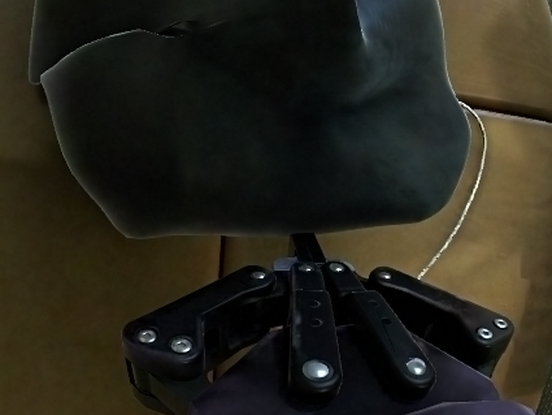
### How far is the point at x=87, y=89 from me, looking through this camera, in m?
0.070

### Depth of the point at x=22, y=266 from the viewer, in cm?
11.2

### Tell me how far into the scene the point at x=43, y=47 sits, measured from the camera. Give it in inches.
3.3

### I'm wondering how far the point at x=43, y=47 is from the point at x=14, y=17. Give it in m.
0.046

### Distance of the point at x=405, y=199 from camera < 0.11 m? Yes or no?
no

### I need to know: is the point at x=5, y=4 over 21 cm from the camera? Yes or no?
no

